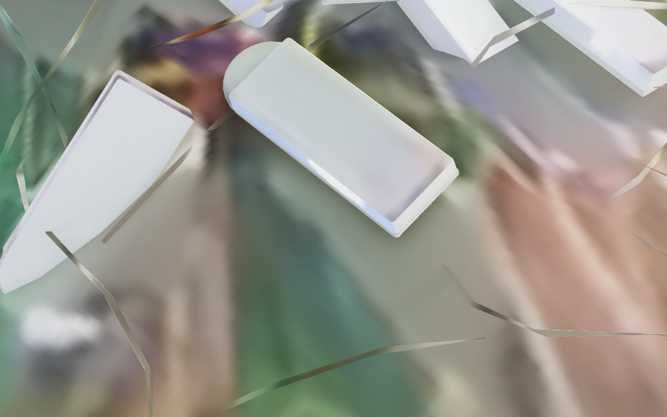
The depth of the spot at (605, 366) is 37 centimeters.
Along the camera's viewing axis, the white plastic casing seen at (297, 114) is 39 centimeters out.
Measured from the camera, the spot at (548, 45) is 42 centimeters away.
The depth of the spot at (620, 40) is 41 centimeters.
